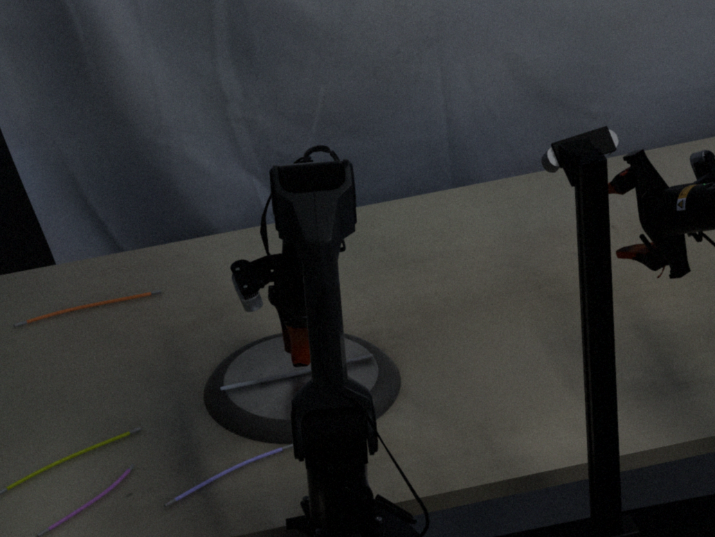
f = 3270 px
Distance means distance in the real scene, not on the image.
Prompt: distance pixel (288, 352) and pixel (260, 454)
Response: 0.17 m.

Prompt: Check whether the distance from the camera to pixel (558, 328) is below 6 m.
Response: Yes.

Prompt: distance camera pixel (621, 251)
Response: 4.09 m.

